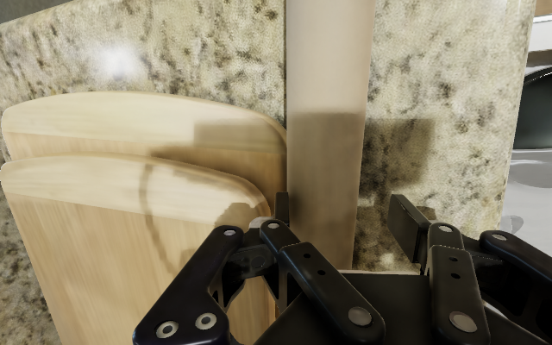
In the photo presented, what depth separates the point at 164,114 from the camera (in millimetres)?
203

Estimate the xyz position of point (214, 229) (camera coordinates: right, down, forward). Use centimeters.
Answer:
(-2.6, 2.4, 11.7)

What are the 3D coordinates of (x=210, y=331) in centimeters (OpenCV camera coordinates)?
(-1.7, 4.0, 7.1)

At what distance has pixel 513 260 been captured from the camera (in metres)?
0.102

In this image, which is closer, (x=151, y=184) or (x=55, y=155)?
(x=151, y=184)

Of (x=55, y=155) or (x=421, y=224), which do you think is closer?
(x=421, y=224)

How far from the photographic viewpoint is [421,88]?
15.5cm

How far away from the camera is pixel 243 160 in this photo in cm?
19.2

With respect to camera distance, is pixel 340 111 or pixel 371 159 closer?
pixel 340 111

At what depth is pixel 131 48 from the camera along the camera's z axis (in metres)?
0.215

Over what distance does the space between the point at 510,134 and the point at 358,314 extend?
5.73 inches

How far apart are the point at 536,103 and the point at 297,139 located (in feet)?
0.755

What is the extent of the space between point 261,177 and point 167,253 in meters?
0.105

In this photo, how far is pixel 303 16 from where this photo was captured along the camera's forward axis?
0.415 ft

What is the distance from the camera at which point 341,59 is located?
12.7cm

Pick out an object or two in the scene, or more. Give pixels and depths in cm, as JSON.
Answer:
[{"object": "wooden cutting board", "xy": [209, 126], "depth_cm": 19.3}]

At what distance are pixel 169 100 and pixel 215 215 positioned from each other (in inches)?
3.45

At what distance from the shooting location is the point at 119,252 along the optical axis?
9.77 inches
